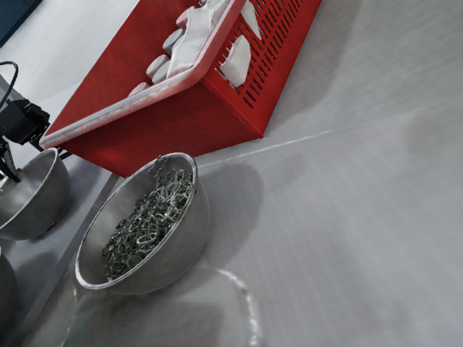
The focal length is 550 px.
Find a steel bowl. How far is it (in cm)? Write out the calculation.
Location: (33, 210)
Endpoints: (2, 238), (64, 164)
Size in pixels = sqrt((64 - 2)**2 + (238 - 164)**2) = 97 px
Real size ~ 16.5 cm
Depth = focal length * real size / size in pixels = 550 * 16.5 / 97 = 93.6 cm
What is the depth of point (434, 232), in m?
0.446
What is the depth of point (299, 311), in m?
0.488
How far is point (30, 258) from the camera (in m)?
0.966
